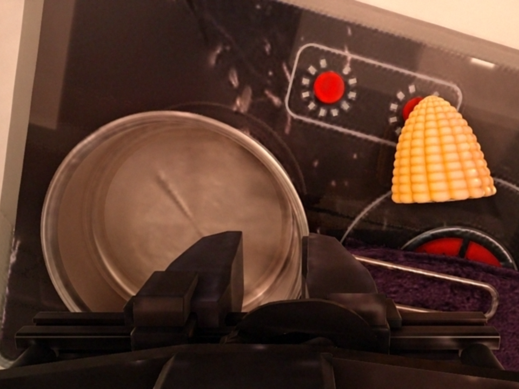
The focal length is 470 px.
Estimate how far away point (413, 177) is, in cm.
16.5
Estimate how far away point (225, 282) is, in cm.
10.5
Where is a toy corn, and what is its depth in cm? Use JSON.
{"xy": [438, 159], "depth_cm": 16.2}
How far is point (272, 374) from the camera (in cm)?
7.3
